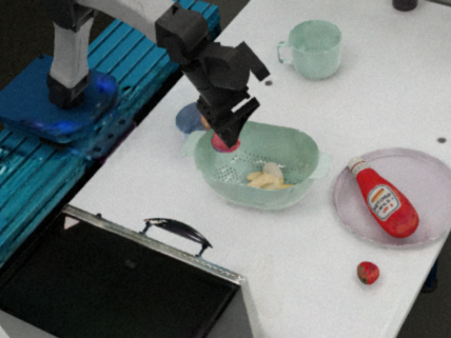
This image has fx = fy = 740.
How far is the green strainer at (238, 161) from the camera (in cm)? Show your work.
Physical span ≈ 30.4 cm
Endpoints: (182, 152), (325, 176)
Span in the image = √((325 - 182)² + (176 - 152)²) = 145 px
Distance from the camera = focal length · physical span / span in the image = 740 · 30.4 / 145 = 155.1 cm
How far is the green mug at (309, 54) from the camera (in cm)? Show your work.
Physical span ≈ 14.3 cm
Endpoints: (309, 20), (309, 77)
Span in the image = 77 - 20 = 57 px
Distance from the camera = focal length · physical span / span in the image = 740 · 14.3 / 57 = 185.6 cm
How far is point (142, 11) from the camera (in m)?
1.258
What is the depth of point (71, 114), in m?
1.624
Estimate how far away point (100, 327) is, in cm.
116.1
